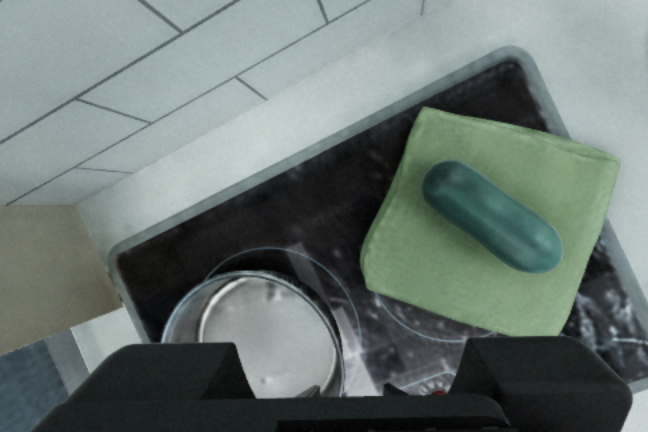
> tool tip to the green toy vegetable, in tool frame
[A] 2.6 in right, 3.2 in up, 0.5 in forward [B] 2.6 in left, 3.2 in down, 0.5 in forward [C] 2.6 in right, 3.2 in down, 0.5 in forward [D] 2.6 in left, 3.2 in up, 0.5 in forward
[A] 2.6 in right, 3.2 in up, 0.5 in forward
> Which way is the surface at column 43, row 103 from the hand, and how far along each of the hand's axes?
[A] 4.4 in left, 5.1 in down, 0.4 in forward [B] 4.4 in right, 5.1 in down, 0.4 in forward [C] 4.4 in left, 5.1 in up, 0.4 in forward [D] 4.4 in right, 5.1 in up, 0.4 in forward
[C] 4.4 in left, 5.1 in up, 0.4 in forward
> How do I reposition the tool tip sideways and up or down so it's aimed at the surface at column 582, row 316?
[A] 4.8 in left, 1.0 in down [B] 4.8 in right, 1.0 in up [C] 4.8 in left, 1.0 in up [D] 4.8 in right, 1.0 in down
[B] 4.8 in right, 1.0 in up
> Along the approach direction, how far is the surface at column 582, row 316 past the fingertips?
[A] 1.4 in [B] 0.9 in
[B] 0.9 in
